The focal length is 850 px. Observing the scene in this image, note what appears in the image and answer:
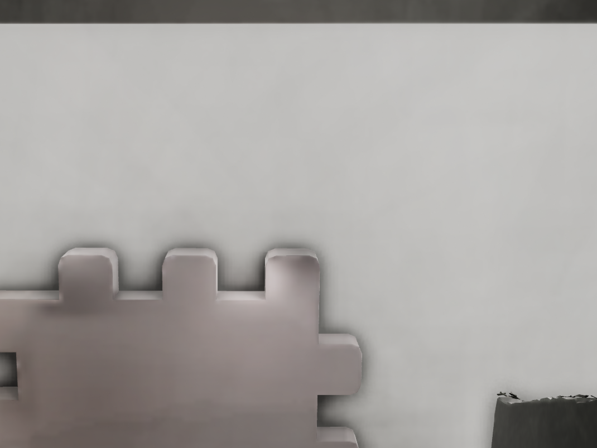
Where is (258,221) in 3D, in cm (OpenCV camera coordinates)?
(-0.5, 0.0, 11.6)

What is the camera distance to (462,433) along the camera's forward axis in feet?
0.402

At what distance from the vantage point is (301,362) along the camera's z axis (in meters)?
0.114

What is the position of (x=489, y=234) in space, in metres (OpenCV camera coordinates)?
(0.026, 0.001, 0.118)

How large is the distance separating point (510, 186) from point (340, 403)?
1.51 inches

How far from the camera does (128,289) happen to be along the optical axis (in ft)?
0.382

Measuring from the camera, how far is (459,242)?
0.386 ft

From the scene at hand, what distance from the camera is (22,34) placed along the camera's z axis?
0.361ft

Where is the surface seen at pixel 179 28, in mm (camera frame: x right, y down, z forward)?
(-16, -25, 111)

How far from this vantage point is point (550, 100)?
115 mm

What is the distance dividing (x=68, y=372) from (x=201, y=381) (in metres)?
0.018

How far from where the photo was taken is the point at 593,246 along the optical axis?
0.390 ft

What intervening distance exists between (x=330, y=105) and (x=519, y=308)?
3.9 cm

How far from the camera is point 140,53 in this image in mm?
111

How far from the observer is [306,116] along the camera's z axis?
11.4 cm

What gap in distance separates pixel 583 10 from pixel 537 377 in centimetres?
10.1

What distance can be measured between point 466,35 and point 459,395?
5.0 cm

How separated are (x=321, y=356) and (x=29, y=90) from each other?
52 mm
